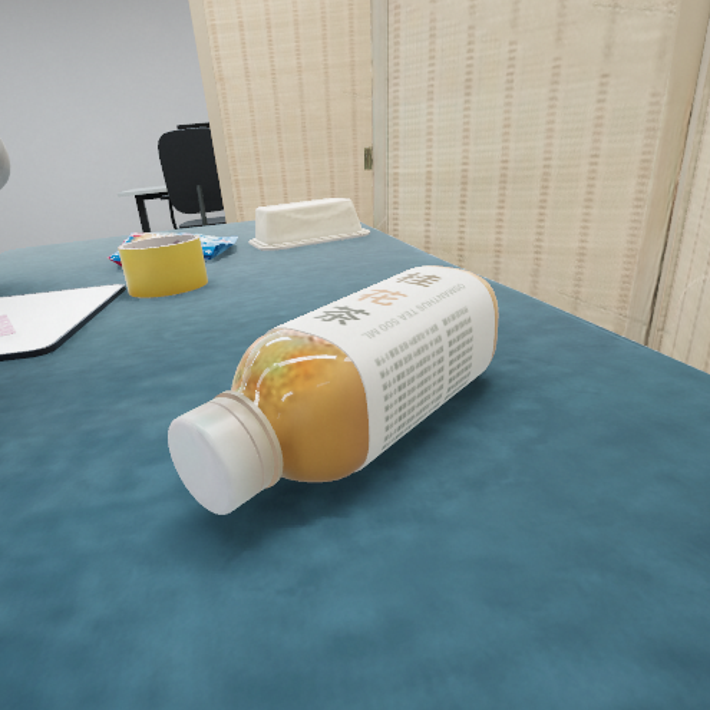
Using depth, how far is the yellow tape roll at pixel (168, 277) from the spot at pixel (613, 72)? Measure in centimeters. Answer in a sentence.
I'd say 62.8 cm.

I'm trying to tell which is farther from the camera, the amber drink bottle at pixel (386, 383) or the yellow tape roll at pixel (168, 277). Answer in a sentence.
The yellow tape roll lies farther out.

Distance of the spot at pixel (243, 495) from the lens? Measure in centimeters. Answer in a sentence.
I'd estimate 16.9 cm.

distance from the spot at pixel (349, 144) to the amber drink bottle at pixel (386, 383)? Measure in centimeters. Tell me briefly.
Around 132.5 cm.

Determine whether the spot at pixel (65, 296) is located at a distance greater than 96 cm from the camera. (Y/N)
N.

For this photo, is the spot at pixel (644, 115) or the spot at pixel (254, 485) closer to the camera? Answer in a sentence.
The spot at pixel (254, 485) is closer to the camera.

The spot at pixel (524, 92) and the spot at pixel (349, 144): which is further from the camera? Answer in a sentence.
The spot at pixel (349, 144) is further.

